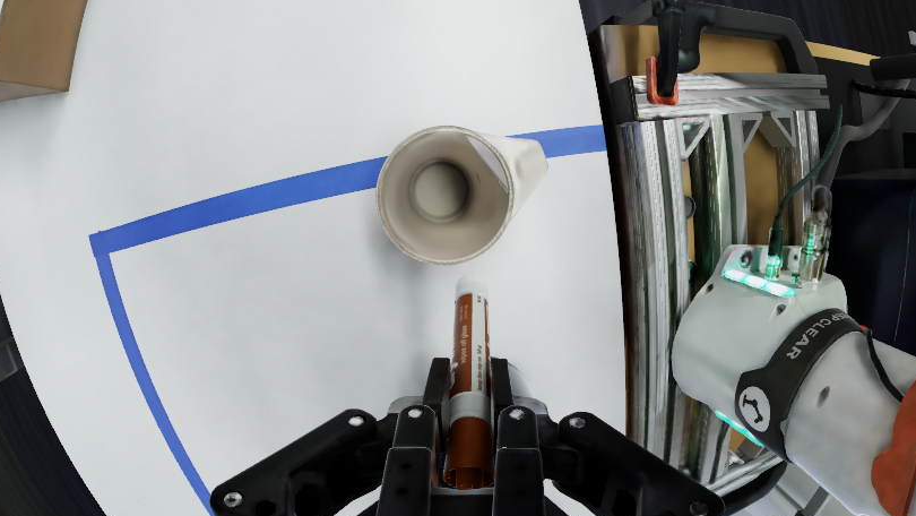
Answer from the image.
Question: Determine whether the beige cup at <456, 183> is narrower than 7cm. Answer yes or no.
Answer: no

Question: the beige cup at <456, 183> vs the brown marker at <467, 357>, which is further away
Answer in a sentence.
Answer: In terms of distance to the camera, between the beige cup at <456, 183> and the brown marker at <467, 357> the larger belongs to the beige cup.

